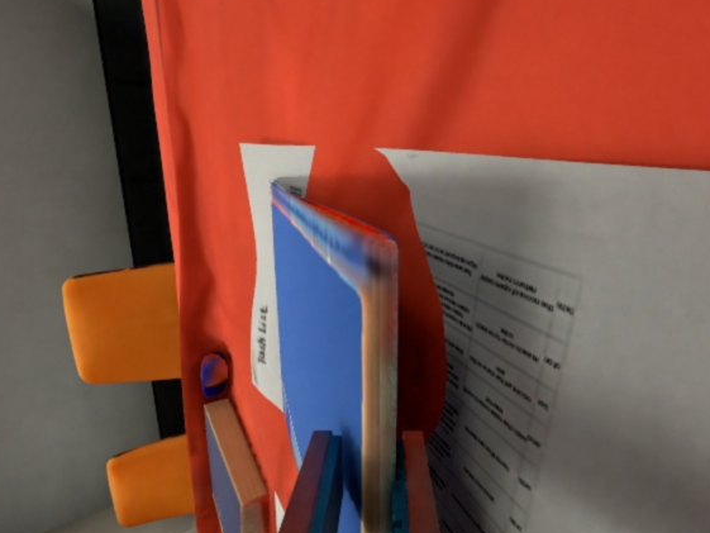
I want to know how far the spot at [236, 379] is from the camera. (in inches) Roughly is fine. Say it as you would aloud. twenty-two inches
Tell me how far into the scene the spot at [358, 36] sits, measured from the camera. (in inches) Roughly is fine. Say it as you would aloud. six inches
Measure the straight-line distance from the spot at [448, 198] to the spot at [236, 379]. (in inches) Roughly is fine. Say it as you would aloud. twenty inches
